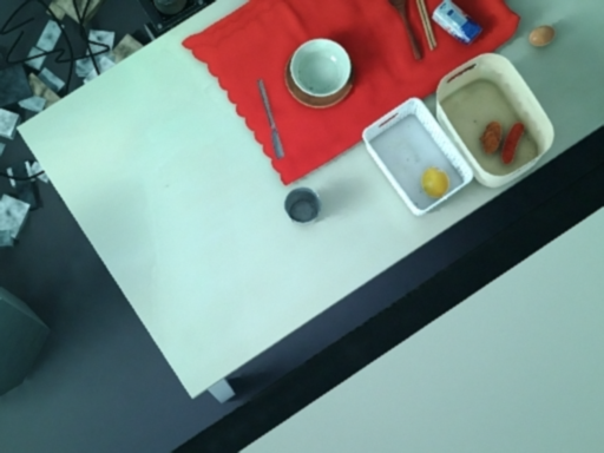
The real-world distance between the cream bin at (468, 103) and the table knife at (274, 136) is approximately 1.4 ft.
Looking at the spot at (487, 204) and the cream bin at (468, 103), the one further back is the spot at (487, 204).
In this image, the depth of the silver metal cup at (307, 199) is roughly 9.7 ft.
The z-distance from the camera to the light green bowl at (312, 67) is 9.8 ft.
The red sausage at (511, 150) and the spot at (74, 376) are 4.5 ft apart.
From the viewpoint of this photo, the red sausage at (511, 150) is 9.6 ft away.
